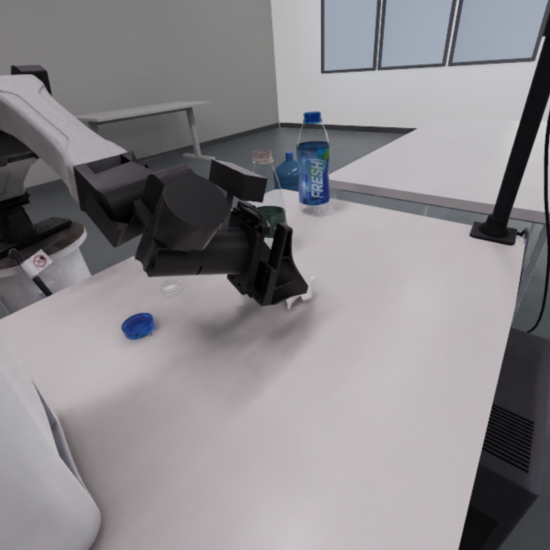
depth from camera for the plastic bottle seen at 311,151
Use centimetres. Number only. 63.2
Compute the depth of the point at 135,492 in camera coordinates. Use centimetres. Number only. 27.7
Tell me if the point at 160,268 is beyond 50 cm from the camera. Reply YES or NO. NO
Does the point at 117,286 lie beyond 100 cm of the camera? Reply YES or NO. NO
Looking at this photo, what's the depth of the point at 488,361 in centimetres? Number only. 34.9
